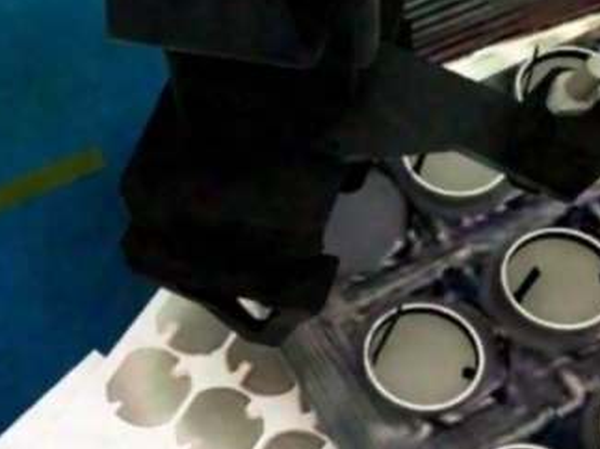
Operator: Give me the depth of the spot at pixel (229, 86). (Unit: m)
Robot: approximately 0.293 meters
Operator: distance from the spot at pixel (545, 114) to the spot at pixel (201, 245), in m?
Robot: approximately 0.108 meters
Operator: i need the depth for the spot at pixel (379, 78)
(Unit: m)
Robot: approximately 0.328 meters
